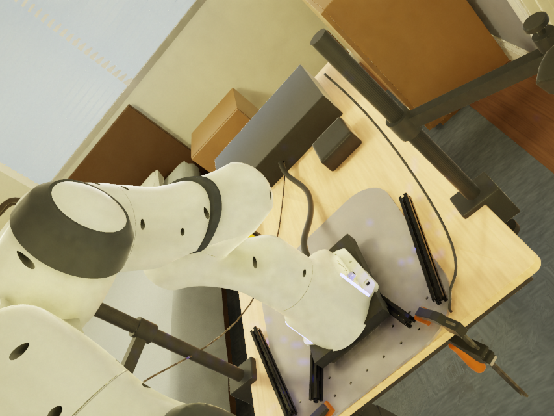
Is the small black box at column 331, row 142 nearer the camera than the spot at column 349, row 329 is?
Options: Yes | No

No

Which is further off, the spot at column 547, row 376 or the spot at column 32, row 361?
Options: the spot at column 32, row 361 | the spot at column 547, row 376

the spot at column 547, row 376

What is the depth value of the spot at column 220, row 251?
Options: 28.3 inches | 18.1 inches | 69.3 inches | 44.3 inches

28.3 inches

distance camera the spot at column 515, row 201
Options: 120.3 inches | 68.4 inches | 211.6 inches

68.4 inches

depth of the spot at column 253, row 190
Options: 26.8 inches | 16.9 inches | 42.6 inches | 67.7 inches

26.8 inches

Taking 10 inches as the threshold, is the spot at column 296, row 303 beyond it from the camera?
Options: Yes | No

Yes

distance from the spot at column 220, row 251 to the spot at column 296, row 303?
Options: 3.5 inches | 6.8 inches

6.8 inches

